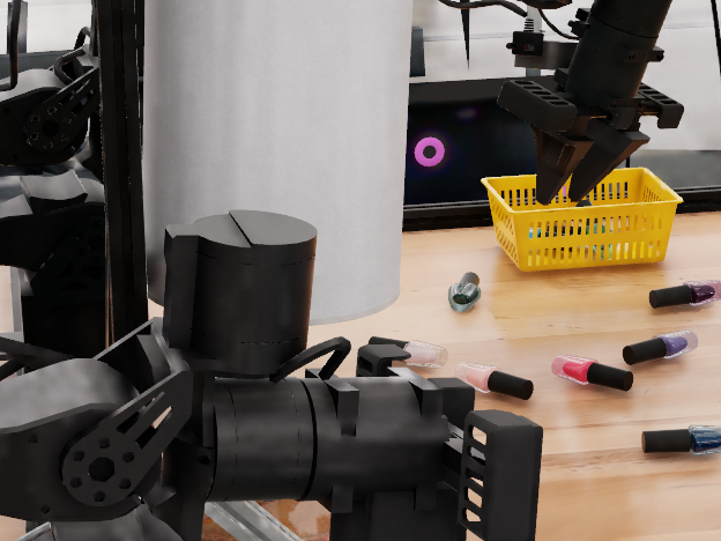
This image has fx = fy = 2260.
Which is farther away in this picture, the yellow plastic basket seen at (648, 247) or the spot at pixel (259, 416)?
The more distant is the yellow plastic basket seen at (648, 247).
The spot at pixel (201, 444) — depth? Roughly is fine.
It's 1.0 m away.
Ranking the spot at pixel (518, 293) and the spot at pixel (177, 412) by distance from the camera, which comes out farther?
The spot at pixel (518, 293), by depth.
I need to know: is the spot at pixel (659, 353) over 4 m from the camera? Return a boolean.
false
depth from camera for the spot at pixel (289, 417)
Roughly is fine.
It's roughly 1.0 m from the lens.
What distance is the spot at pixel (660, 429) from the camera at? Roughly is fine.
About 1.6 m from the camera.
